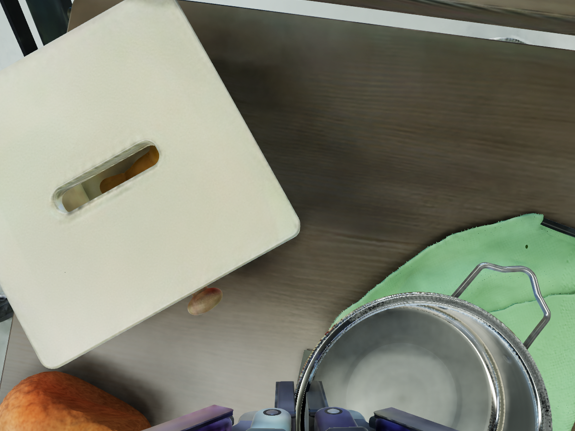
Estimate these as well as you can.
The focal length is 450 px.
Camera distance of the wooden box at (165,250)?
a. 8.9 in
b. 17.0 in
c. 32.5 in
a. 8.9 in

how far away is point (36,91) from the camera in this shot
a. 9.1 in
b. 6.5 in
a. 9.1 in

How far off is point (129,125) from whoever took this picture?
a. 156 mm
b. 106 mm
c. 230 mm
c. 230 mm

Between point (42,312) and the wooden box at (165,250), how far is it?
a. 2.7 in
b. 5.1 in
a. 2.7 in

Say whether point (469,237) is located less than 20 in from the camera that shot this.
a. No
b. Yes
b. Yes

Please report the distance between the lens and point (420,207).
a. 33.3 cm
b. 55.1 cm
a. 33.3 cm

